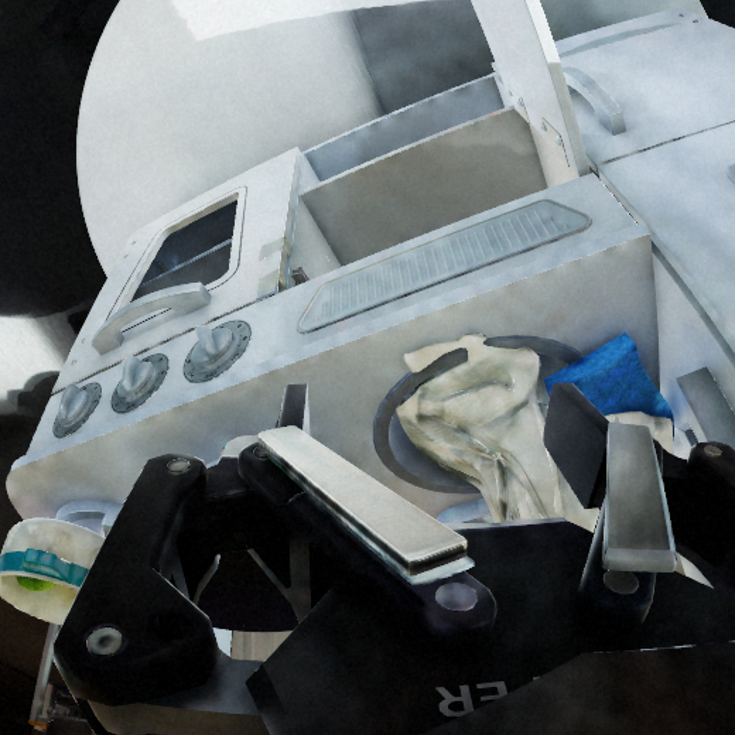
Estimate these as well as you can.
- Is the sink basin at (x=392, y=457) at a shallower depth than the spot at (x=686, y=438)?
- No
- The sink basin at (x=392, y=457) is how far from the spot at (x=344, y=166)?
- About 38 cm
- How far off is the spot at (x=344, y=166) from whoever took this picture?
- About 62 cm
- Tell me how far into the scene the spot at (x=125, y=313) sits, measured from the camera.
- About 43 cm
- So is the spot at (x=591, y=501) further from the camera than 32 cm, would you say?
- No
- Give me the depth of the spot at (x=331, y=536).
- About 9 cm
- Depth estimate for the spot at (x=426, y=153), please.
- About 50 cm
